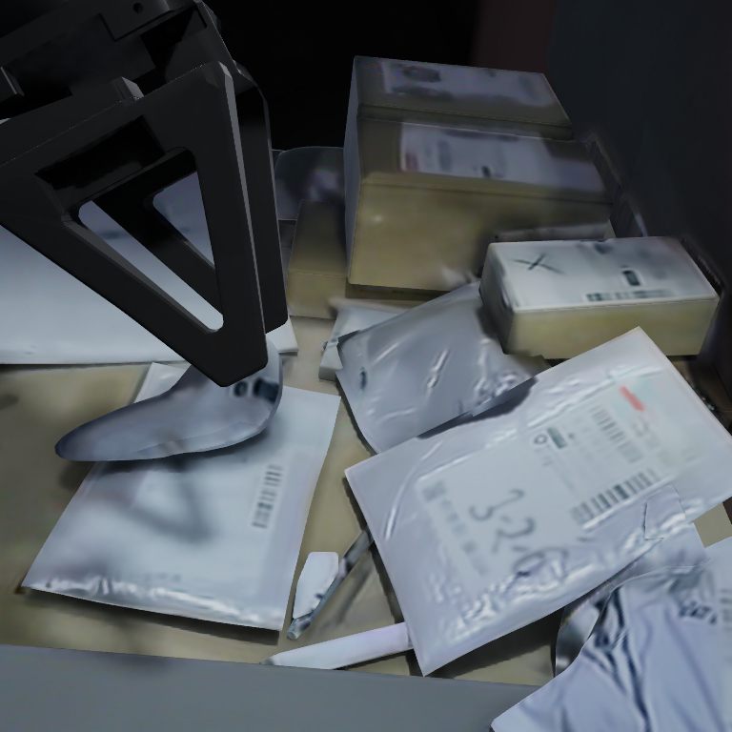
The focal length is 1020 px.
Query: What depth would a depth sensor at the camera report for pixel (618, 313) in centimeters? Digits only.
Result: 59.4
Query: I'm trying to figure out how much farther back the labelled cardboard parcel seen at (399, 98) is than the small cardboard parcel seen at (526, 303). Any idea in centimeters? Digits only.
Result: 13.1
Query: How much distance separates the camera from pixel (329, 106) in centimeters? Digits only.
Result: 220.9
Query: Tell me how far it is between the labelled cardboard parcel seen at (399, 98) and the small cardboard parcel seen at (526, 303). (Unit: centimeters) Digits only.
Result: 21.2
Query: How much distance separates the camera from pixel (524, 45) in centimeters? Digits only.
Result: 146.0
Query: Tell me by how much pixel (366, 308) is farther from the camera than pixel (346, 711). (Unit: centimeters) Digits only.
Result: 28.0
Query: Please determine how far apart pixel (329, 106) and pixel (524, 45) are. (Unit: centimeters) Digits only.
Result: 81.6
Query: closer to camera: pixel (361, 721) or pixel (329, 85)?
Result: pixel (361, 721)
